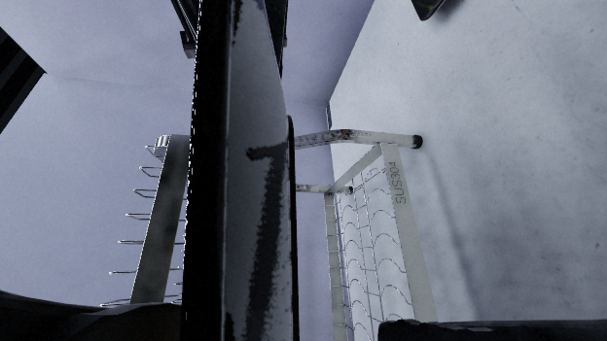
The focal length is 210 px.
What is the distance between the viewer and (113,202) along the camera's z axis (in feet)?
1.934

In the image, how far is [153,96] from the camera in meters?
0.770

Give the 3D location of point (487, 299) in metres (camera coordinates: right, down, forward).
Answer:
(0.207, 0.145, 0.233)

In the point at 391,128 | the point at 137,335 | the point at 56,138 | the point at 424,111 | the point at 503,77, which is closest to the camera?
the point at 137,335

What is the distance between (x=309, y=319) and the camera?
56.5cm

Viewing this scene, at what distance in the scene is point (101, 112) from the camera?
0.700 meters

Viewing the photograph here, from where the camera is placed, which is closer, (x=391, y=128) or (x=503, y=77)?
(x=503, y=77)

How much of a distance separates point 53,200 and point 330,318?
0.805 metres

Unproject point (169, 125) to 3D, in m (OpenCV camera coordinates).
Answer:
(-0.461, -0.155, 0.732)

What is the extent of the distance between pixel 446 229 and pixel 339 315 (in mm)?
321

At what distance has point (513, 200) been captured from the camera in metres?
0.215

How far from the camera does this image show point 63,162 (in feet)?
1.991

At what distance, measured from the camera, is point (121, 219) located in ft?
1.890

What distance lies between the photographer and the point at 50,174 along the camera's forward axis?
1.923 ft

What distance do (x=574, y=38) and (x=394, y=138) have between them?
189 mm

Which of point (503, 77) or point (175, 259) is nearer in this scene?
point (503, 77)

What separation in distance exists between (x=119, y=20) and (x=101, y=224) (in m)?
0.559
